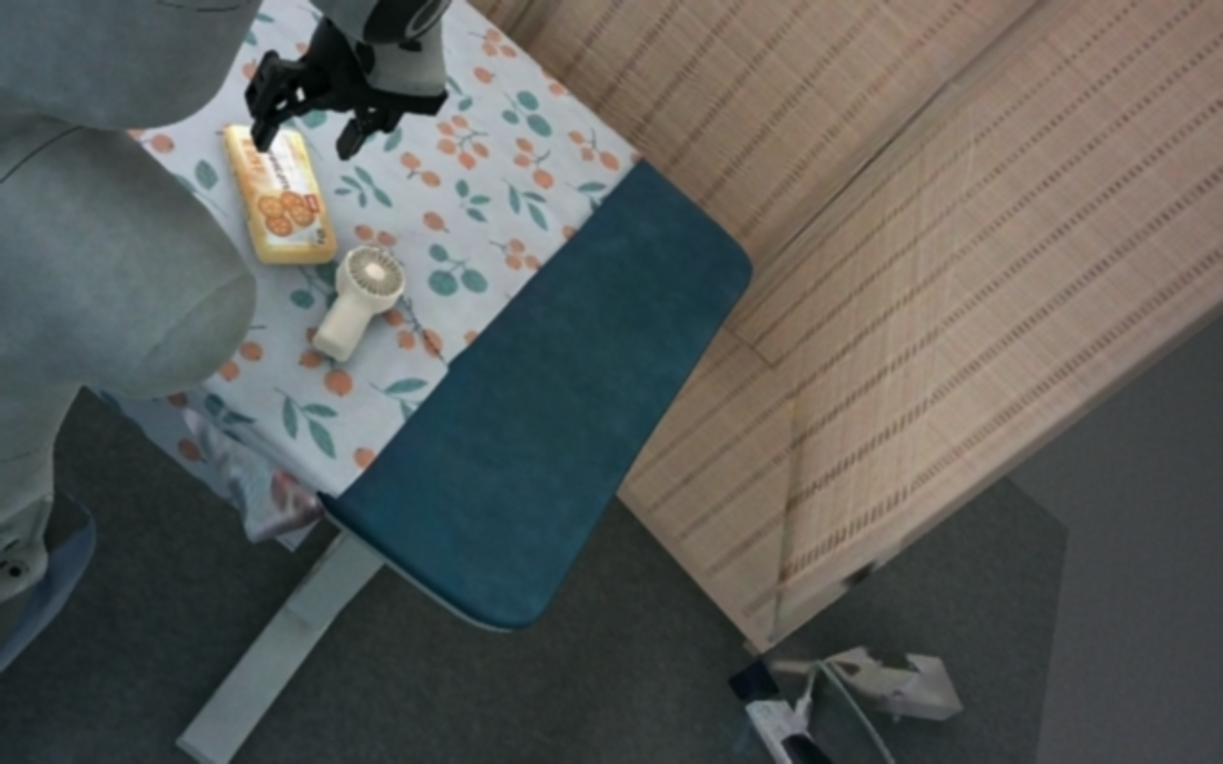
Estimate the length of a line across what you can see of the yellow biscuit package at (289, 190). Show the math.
True size ≈ 8.1 cm
Edge pixels: (240, 206), (317, 182)
Size in the image = √((317 - 240)² + (206 - 182)²) = 81 px
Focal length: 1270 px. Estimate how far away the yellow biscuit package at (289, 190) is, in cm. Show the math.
Depth = focal length · true size / size in the image = 1270 · 8.1 / 81 = 127.0 cm
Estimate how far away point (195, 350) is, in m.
0.657
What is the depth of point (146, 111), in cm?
58.0
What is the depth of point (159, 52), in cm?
55.2
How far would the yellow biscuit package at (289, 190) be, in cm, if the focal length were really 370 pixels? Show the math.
Depth = focal length · true size / size in the image = 370 · 8.1 / 81 = 37.0 cm
